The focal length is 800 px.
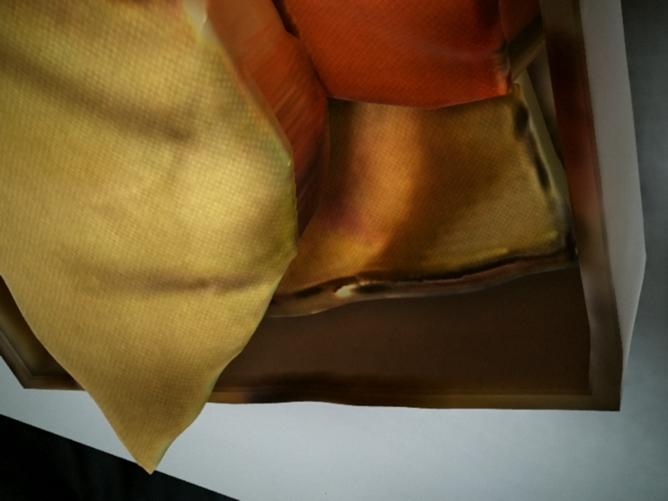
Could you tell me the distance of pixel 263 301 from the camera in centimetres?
12.9

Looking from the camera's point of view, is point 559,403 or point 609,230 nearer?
point 609,230

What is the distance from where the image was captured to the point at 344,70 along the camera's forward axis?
5.08 inches

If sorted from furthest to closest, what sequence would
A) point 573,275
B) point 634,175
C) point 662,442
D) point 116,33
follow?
1. point 662,442
2. point 573,275
3. point 634,175
4. point 116,33

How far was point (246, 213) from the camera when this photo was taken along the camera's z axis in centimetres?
11.5

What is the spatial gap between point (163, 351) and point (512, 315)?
78 millimetres

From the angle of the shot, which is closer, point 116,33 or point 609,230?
point 116,33

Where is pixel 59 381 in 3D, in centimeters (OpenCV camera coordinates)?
(-6.9, 3.3, 20.2)

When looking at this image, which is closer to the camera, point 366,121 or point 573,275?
point 366,121

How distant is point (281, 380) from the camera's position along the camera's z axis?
0.175 m

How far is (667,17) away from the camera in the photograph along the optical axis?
165 mm

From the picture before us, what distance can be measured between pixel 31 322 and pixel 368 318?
74mm

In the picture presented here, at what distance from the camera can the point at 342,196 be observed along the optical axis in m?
0.166

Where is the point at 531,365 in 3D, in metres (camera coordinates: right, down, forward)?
(0.039, 0.022, 0.156)

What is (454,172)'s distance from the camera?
15.7 cm

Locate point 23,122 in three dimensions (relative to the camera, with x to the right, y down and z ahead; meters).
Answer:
(-0.044, -0.018, 0.115)

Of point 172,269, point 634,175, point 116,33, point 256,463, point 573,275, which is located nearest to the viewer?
point 116,33

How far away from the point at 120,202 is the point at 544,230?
8.8cm

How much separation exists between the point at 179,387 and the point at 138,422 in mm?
10

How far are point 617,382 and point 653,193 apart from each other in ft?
0.216

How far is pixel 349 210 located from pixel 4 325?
0.095m

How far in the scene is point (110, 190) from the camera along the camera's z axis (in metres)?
0.115

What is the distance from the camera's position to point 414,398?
0.160 m
